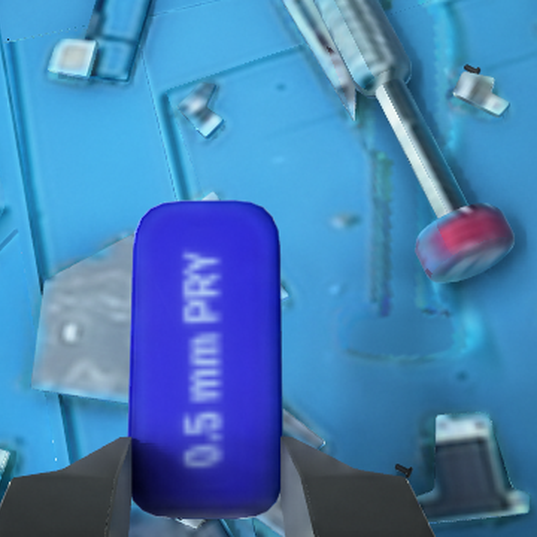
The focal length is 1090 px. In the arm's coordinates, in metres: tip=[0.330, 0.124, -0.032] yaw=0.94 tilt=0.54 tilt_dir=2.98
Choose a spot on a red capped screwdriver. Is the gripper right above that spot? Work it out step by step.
Red capped screwdriver: at (443, 258)
Going straight down, the gripper lands at: (283, 489)
Gap right in the picture: about 0.035 m
Gap up in the picture: about 0.043 m
Picture right, in the arm's axes = (cos(yaw), sin(yaw)) = (cos(0.94), sin(0.94)) = (0.590, 0.808)
Picture up, in the arm's axes = (-sin(yaw), cos(yaw)) = (-0.808, 0.590)
Move = gap right * picture right + gap up * picture up = 0.035 * (0.590, 0.808) + 0.043 * (-0.808, 0.590) = (-0.014, 0.054) m
Target = tip + move = (0.330, 0.124) + (-0.014, 0.054) = (0.316, 0.178) m
Distance to move = sqrt((-0.014)^2 + 0.054^2) = 0.056 m
Lined up (within 0.02 m)? 0.056 >= 0.02, so no
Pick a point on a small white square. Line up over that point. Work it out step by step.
Small white square: at (81, 49)
Going straight down, the gripper lands at: (283, 489)
Gap right in the picture: about -0.047 m
Gap up in the picture: about 0.105 m
Picture right, in the arm's axes = (cos(yaw), sin(yaw)) = (cos(0.94), sin(0.94)) = (0.590, 0.808)
Picture up, in the arm's axes = (-sin(yaw), cos(yaw)) = (-0.808, 0.590)
Move = gap right * picture right + gap up * picture up = -0.047 * (0.590, 0.808) + 0.105 * (-0.808, 0.590) = (-0.113, 0.024) m
Target = tip + move = (0.330, 0.124) + (-0.113, 0.024) = (0.217, 0.148) m
Distance to move = sqrt((-0.113)^2 + 0.024^2) = 0.116 m
Lined up before the move (within 0.02 m)? 0.116 >= 0.02, so no
